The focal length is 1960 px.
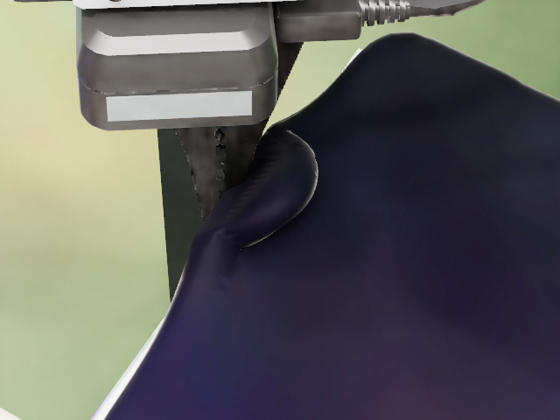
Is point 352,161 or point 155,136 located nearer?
point 352,161

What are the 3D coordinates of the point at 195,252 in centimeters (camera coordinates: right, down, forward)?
(-2.1, 1.1, 48.8)

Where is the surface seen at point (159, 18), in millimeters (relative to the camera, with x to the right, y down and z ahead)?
(-25, -39, 402)

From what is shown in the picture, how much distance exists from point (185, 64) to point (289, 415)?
4.21 inches

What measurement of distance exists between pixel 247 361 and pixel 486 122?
0.094 meters

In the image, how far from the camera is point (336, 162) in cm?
50.5

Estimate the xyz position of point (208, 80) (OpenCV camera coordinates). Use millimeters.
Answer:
(-15, -27, 402)

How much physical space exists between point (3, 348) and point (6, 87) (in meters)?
0.200

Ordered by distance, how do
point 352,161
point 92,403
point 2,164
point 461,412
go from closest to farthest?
point 461,412 < point 352,161 < point 92,403 < point 2,164

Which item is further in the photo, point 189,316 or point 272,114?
point 272,114

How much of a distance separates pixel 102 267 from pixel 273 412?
2.654 feet

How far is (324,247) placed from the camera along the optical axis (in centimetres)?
49.1

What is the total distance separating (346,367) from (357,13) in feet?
0.336

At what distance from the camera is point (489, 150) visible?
20.06 inches

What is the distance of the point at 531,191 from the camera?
503 millimetres

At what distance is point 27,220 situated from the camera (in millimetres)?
1287

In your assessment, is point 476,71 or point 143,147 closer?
point 476,71

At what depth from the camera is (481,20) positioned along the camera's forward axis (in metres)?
1.375

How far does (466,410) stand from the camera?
0.471 meters

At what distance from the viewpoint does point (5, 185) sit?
1.301 meters

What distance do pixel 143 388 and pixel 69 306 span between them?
789 millimetres

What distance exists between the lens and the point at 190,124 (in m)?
0.411

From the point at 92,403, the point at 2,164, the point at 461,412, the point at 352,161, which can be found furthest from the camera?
the point at 2,164
